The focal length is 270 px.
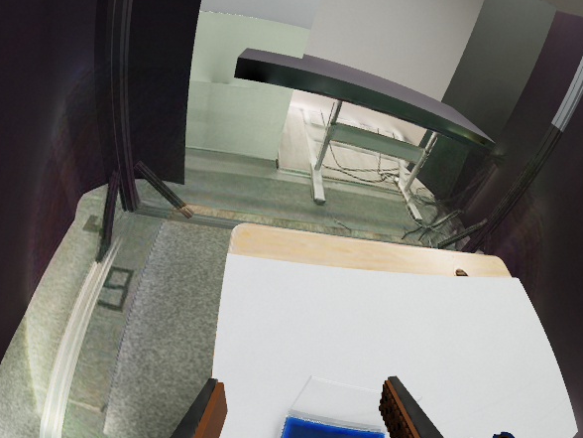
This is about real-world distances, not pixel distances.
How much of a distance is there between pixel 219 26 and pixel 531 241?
7.080 ft

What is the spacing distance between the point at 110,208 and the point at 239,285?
87.1 cm

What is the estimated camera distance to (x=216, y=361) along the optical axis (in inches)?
12.10

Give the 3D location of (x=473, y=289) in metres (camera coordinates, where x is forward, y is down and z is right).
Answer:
(0.513, 0.165, 0.420)

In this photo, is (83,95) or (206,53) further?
(206,53)

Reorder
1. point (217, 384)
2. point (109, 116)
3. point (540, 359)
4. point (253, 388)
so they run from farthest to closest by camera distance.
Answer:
point (109, 116) → point (540, 359) → point (253, 388) → point (217, 384)

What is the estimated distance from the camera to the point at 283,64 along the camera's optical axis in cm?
109.6

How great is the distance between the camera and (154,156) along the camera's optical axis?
3.725 feet

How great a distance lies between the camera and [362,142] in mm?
1643

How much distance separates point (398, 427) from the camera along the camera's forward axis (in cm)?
8.1

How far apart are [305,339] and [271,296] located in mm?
84

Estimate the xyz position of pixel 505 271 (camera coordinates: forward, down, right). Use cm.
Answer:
(62.6, 16.2, 64.2)

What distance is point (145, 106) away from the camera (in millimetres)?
965

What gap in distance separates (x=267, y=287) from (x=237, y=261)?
0.066 meters

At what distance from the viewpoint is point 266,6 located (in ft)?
3.670

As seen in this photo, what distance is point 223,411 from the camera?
103mm

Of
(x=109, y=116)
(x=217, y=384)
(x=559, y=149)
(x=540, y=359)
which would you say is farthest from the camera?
(x=559, y=149)

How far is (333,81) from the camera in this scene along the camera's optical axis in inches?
44.34

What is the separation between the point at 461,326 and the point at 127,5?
1.259 metres

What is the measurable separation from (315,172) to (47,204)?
1550 mm

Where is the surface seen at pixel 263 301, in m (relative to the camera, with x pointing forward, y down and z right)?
(0.392, 0.124, -0.042)

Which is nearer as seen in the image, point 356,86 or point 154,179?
point 154,179

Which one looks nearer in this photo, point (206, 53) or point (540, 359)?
point (540, 359)
